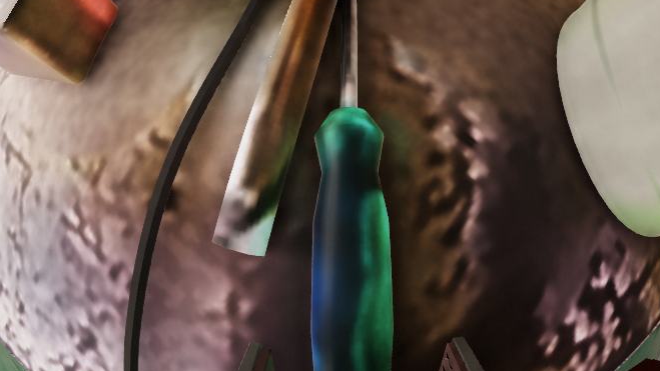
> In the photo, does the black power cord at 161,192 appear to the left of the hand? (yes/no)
yes
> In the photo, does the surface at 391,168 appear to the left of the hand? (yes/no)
no
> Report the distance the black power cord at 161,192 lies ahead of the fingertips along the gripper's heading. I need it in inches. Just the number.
1.8
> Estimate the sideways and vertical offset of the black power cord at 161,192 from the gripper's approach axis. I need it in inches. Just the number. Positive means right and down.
[-3.1, -1.7]
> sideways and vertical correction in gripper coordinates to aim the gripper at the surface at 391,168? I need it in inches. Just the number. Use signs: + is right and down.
[0.6, -2.0]
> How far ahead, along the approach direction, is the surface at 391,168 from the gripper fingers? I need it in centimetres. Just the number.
5.8
